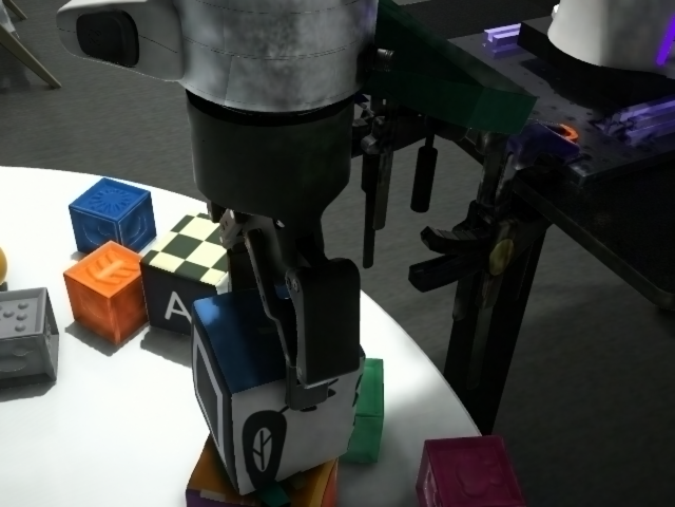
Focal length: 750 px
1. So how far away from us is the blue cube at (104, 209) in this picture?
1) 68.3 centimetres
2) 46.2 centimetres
1
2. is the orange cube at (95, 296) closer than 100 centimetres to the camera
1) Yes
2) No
1
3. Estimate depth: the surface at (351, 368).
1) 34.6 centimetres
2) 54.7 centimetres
1
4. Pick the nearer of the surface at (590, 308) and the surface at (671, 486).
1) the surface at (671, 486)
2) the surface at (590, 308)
1
